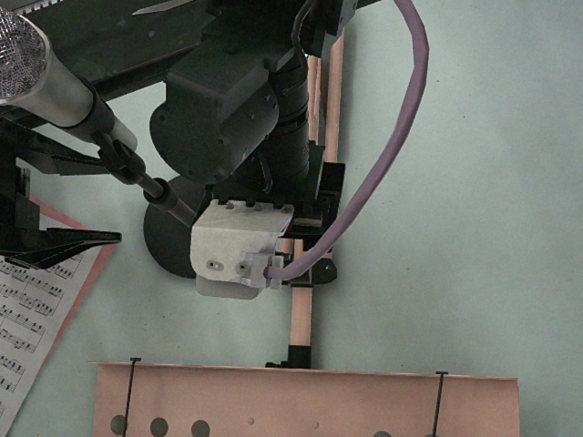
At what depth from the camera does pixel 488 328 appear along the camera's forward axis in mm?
666

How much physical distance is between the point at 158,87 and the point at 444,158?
33.6 centimetres

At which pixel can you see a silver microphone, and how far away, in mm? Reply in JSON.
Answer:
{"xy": [53, 103], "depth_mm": 412}

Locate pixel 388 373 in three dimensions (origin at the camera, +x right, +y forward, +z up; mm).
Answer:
(81, 557, -130)

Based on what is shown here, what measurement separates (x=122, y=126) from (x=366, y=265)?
29.5cm

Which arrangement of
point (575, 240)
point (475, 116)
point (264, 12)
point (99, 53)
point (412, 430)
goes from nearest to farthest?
point (264, 12) → point (412, 430) → point (575, 240) → point (475, 116) → point (99, 53)

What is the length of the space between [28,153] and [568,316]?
0.531m

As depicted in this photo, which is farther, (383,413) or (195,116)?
(383,413)

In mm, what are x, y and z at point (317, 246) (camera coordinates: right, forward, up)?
(13, 331, -14)

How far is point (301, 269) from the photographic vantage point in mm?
351

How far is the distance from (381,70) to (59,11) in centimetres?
39.3

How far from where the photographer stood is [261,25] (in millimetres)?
406

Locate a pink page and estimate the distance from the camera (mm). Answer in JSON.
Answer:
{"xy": [99, 265], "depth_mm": 733}

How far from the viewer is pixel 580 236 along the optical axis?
67.5 cm

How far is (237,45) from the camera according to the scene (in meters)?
0.387

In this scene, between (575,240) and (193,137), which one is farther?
(575,240)

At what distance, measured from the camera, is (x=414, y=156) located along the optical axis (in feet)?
2.352

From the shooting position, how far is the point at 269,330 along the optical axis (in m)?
0.694

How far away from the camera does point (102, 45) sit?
2.595ft
